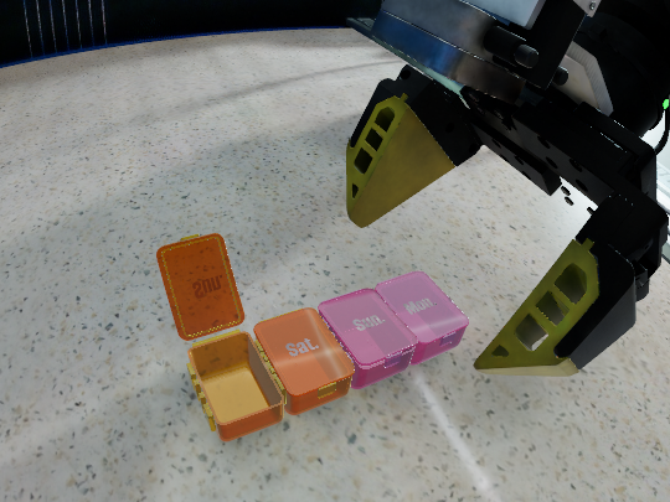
1. Compute the depth of the point at x=482, y=143 in camera coordinates.
0.253 m
2. Can you estimate how far the point at x=89, y=253 is from the point at x=599, y=51?
0.270 m
3. distance from camera to the point at x=89, y=253?
0.254 m
4. the depth at the point at x=421, y=20?
0.132 m
5. distance camera the point at x=602, y=16
0.170 m
6. Using depth, how far is the point at x=558, y=263 from the point at x=421, y=20?
0.089 m
